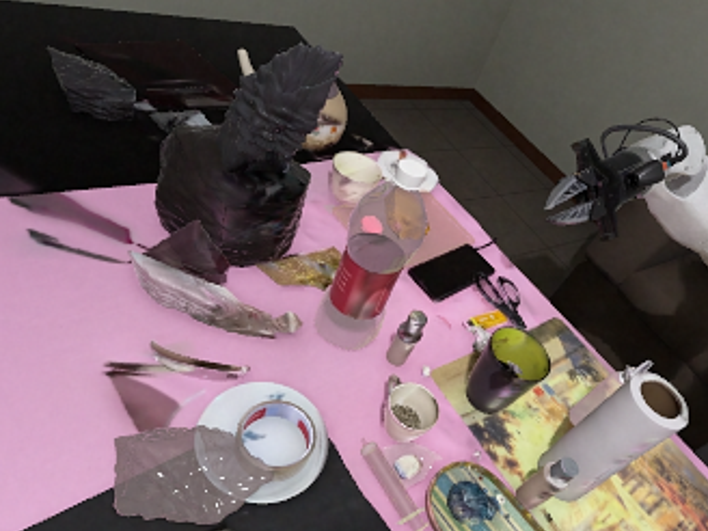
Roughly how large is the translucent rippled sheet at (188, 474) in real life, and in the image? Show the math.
Real size ≈ 15.2 cm
Endpoints: (116, 474), (274, 474)
Size in pixels = 274 − 116 = 158 px
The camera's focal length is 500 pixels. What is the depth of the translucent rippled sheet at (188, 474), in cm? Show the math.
Distance = focal length × real size ÷ size in pixels = 500 × 15.2 ÷ 158 = 48.1 cm
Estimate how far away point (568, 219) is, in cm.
69.5
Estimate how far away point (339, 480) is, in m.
0.571
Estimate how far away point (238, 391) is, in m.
0.585
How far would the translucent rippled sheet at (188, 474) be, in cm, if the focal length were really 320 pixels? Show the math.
Distance = focal length × real size ÷ size in pixels = 320 × 15.2 ÷ 158 = 30.8 cm
